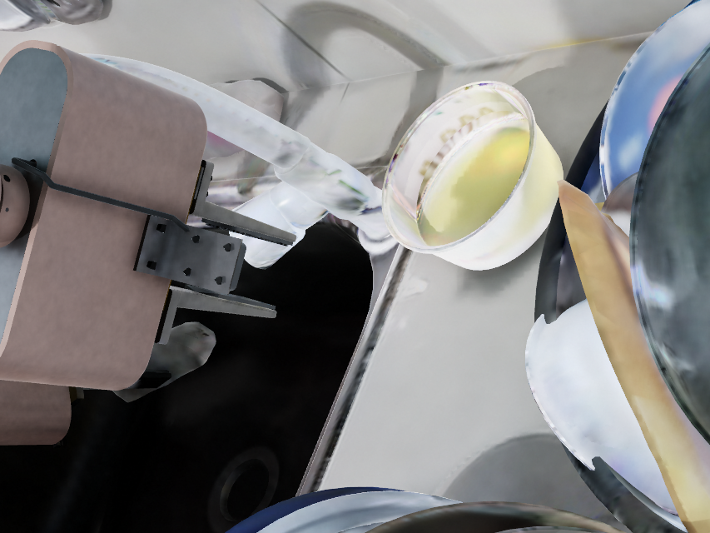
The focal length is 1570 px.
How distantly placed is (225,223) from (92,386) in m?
0.112

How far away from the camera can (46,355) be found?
0.706m

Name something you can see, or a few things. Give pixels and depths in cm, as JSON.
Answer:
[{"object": "white tap", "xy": [312, 178], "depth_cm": 98.3}, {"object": "small round tub", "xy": [471, 148], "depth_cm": 95.8}]

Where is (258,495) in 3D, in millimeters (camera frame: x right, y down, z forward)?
(-74, 174, 1203)

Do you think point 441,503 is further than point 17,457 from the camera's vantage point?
No

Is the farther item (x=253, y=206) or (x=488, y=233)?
(x=253, y=206)

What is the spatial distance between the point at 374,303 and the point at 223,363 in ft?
1.069

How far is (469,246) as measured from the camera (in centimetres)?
89.9

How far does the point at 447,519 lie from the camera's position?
64.1 centimetres

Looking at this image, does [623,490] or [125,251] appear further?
[125,251]

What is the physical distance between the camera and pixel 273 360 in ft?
4.124

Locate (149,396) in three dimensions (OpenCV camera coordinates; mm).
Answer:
(-176, 112, 1349)

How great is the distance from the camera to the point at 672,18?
2.393 feet

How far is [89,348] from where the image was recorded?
726mm

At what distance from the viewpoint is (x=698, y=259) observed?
0.578 metres

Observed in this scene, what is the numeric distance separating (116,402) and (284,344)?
0.623 feet

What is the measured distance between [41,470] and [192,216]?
27.6 cm

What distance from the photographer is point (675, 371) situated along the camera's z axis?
2.004 ft
